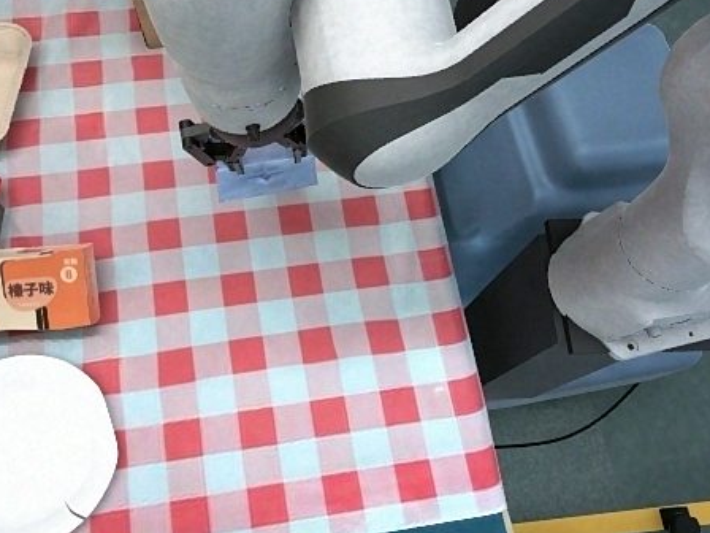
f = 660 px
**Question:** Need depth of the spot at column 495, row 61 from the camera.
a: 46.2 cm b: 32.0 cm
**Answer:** b

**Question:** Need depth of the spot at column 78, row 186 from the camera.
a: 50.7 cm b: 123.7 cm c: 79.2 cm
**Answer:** c

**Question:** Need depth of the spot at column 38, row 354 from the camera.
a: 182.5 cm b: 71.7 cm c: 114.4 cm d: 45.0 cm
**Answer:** b

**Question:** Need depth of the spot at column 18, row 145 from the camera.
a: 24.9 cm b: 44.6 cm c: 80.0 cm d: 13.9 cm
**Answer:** c

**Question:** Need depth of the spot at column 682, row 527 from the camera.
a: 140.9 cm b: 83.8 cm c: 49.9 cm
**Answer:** a

